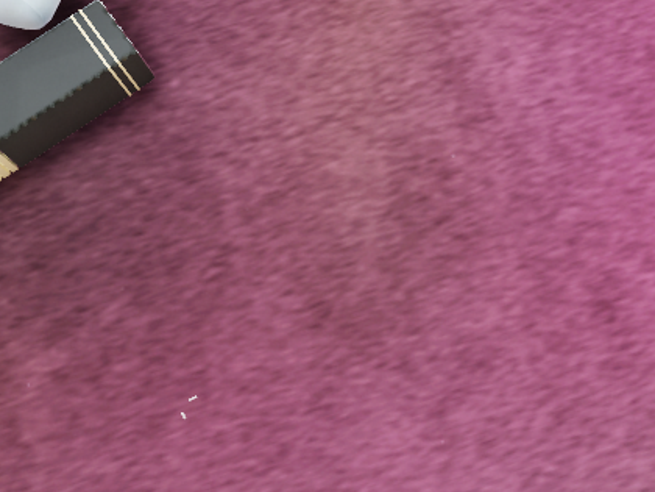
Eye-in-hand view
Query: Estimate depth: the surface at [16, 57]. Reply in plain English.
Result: I'd say 29.2 cm.
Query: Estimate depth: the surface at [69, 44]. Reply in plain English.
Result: I'd say 29.1 cm.
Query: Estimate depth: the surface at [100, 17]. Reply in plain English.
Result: I'd say 29.2 cm.
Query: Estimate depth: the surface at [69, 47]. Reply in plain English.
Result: I'd say 29.1 cm.
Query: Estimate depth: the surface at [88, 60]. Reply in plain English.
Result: I'd say 28.9 cm.
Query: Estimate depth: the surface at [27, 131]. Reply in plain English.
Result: I'd say 29.1 cm.
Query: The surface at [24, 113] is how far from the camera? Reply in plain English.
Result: Depth: 28.8 cm.
